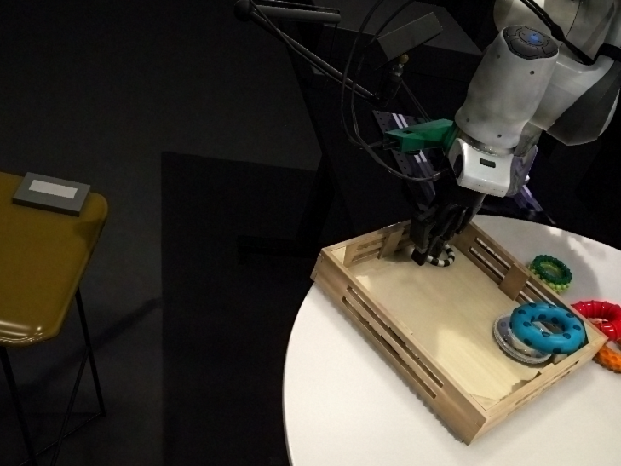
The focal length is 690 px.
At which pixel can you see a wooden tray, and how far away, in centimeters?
(444, 349), 90.3 centimeters

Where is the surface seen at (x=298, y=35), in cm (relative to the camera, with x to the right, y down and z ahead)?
(-3.3, -55.2, 191.8)

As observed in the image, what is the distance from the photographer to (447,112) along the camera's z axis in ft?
5.805

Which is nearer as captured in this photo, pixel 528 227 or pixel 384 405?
pixel 384 405

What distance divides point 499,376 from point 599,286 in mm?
337

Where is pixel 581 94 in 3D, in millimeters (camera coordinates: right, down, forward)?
(344, -175, 875)

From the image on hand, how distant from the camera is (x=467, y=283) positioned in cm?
102.7

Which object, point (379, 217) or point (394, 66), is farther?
point (379, 217)

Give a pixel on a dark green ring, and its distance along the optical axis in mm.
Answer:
(559,263), 1103 mm

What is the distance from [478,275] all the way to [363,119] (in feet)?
2.178

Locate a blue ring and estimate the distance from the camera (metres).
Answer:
(543, 339), 0.888 metres

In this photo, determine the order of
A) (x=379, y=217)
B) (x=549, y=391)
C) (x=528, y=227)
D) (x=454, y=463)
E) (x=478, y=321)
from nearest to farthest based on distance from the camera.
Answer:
(x=454, y=463)
(x=549, y=391)
(x=478, y=321)
(x=528, y=227)
(x=379, y=217)

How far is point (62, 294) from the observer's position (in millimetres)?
1221

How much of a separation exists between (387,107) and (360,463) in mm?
1118

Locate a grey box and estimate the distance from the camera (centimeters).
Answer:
(36, 189), 138.5 centimeters

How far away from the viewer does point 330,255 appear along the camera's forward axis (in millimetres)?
906

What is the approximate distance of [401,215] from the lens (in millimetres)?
1327

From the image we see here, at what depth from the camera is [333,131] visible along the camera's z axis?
1.525m

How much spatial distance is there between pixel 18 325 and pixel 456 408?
73.8 cm

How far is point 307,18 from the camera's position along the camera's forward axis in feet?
4.588

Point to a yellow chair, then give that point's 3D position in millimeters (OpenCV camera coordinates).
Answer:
(18, 296), at (-504, 109, 1180)

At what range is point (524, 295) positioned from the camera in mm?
1049
